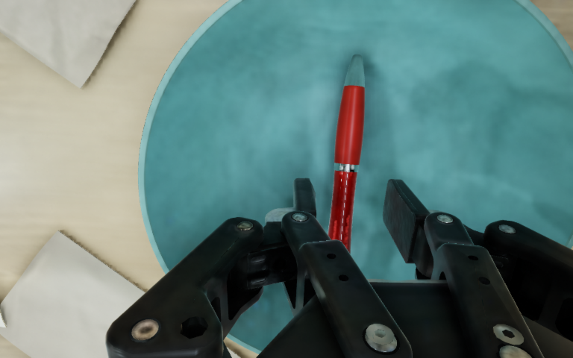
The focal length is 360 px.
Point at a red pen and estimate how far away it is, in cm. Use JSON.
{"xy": [352, 98], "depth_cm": 17.0}
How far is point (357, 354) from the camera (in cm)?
6.8
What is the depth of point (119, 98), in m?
0.192
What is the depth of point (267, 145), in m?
0.196
